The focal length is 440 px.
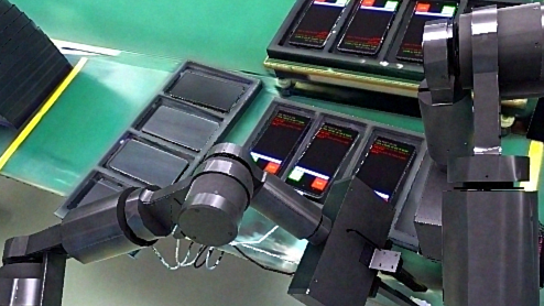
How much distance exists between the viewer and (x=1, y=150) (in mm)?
1018

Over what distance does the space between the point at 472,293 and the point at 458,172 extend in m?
0.091

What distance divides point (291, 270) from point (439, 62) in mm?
435

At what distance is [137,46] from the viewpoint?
1135 millimetres

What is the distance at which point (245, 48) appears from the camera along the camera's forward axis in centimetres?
103.2

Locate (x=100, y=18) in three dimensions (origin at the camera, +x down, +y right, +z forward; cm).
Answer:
(-36.3, -46.1, 125.3)

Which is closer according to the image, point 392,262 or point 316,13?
point 392,262

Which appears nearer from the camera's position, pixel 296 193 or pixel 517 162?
pixel 517 162

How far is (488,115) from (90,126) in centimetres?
87.1

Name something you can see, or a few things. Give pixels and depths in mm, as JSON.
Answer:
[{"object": "gray tray", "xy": [140, 121], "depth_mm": 937}]

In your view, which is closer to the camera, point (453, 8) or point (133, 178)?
point (453, 8)

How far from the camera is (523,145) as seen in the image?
2.329ft

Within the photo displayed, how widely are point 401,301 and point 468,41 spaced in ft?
1.205

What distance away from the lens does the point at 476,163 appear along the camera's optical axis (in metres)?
0.322

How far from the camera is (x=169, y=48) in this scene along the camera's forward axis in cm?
109.9

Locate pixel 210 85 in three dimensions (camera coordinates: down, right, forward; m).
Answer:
(-0.143, -0.128, 0.962)

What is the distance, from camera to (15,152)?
39.48 inches

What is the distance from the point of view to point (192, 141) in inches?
34.54
